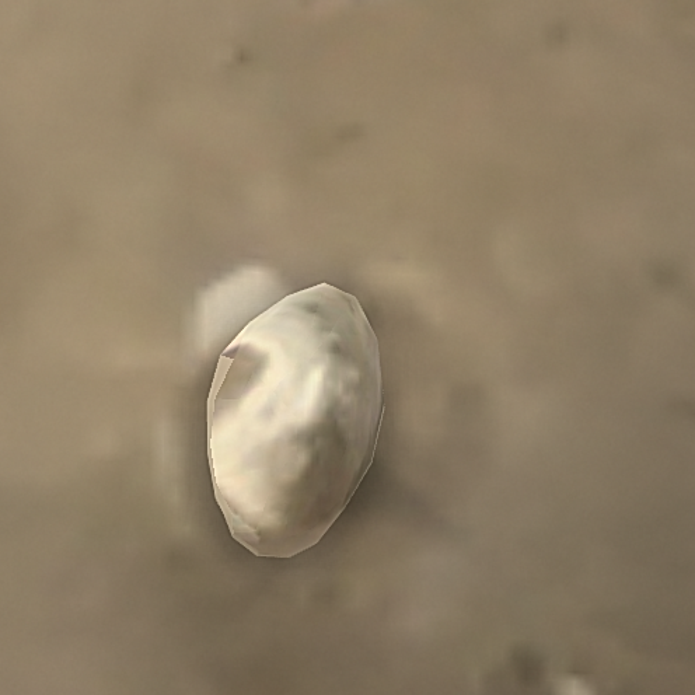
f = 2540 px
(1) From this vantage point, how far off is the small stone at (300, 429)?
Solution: 62.1 cm
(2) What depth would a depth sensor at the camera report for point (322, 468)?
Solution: 62.4 cm
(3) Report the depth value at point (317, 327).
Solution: 62.9 cm
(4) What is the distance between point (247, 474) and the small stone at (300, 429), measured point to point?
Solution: 1.7 cm
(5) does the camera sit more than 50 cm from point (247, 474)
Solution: yep
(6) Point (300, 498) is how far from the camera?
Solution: 62.3 cm
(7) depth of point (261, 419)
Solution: 62.3 cm
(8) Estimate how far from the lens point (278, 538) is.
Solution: 62.9 cm
